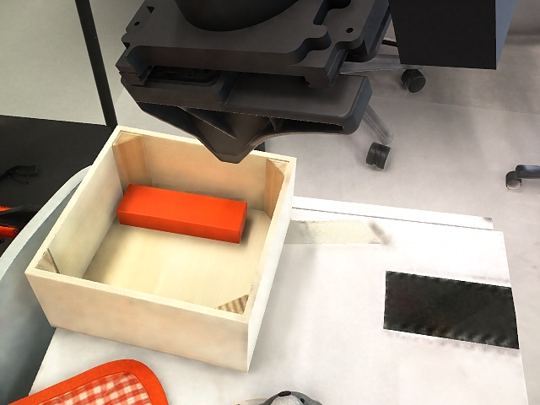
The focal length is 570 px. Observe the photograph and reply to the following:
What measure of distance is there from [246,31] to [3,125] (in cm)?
58.4

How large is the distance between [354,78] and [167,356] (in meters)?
0.232

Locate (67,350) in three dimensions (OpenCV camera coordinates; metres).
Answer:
(-0.128, 0.094, 0.363)

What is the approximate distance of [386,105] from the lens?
72.06 inches

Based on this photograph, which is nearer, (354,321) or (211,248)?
(354,321)

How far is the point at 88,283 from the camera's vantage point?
322 mm

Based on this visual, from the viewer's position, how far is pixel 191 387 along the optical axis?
0.348 m

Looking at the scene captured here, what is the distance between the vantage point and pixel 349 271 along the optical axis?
1.339 ft

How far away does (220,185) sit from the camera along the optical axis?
427 mm

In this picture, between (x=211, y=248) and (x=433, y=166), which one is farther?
(x=433, y=166)

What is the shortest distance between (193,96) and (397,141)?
1562 mm

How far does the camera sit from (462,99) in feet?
6.091

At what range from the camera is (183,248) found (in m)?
0.411

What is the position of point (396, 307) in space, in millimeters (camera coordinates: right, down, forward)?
(85, 71, 388)

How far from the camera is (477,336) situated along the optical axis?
1.230 ft

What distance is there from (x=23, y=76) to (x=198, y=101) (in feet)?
6.205

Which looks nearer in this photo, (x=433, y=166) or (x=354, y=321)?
(x=354, y=321)
